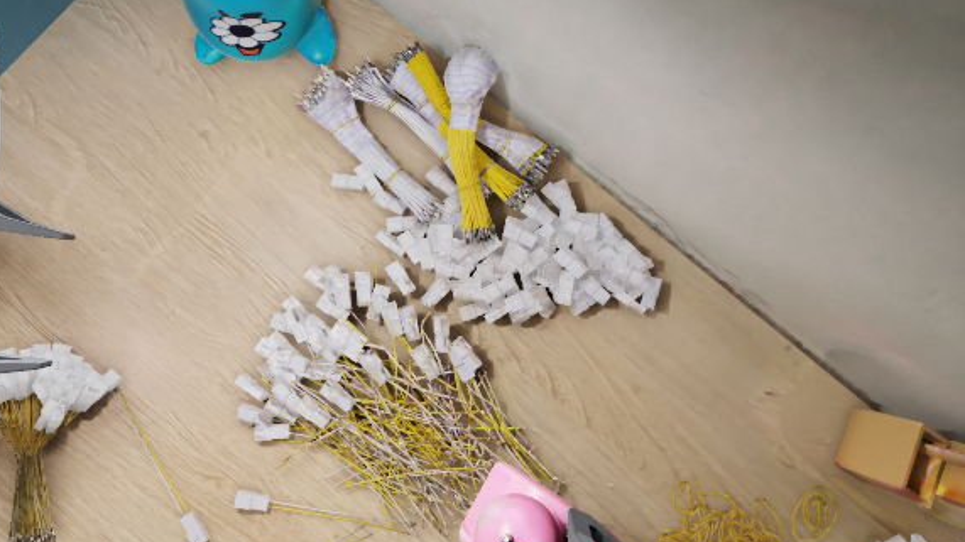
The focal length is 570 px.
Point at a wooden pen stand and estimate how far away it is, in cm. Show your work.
Position in the image: (879, 453)
Edges: (895, 496), (928, 427)
Span in the image = sqrt((928 - 895)^2 + (496 - 427)^2) = 76 px
Physical span: about 6.1 cm
Distance = focal length * physical span / span in the image = 570 * 6.1 / 76 = 45.8 cm
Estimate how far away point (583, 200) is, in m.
0.507
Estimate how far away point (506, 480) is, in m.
0.341
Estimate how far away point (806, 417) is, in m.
0.488
